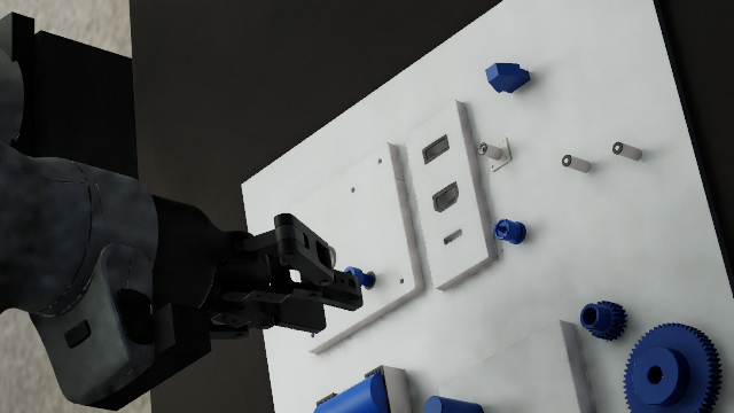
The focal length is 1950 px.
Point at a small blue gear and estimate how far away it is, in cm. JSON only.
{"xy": [603, 317], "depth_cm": 112.8}
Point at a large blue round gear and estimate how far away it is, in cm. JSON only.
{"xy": [673, 381], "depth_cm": 107.7}
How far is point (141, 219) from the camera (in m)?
1.08
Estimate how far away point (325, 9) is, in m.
1.42
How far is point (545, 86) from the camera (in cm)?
122.6
